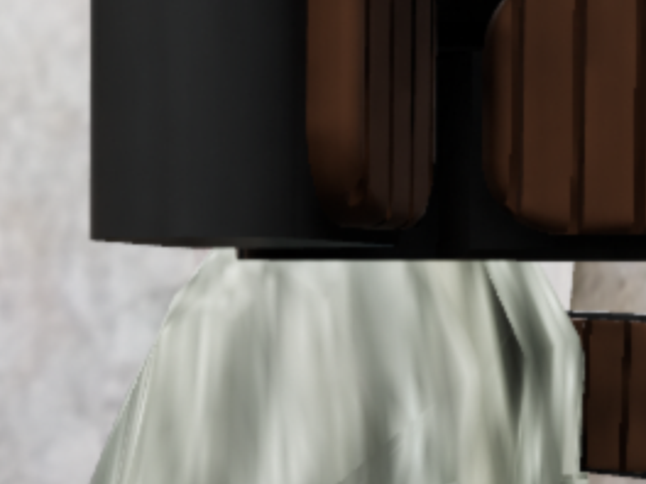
more distant: the spot at x=608, y=377 or the spot at x=219, y=306	The spot at x=608, y=377.
distance camera to the spot at x=243, y=306	3.9 inches.
the spot at x=578, y=399 depth (from camera)	4.0 inches.
the spot at x=351, y=133 distance from lens	1.8 inches.
the spot at x=449, y=409 depth from viewpoint	3.5 inches.
true distance the spot at x=243, y=306 to the spot at x=148, y=8	2.3 inches.
depth at the spot at x=148, y=8	1.7 inches.
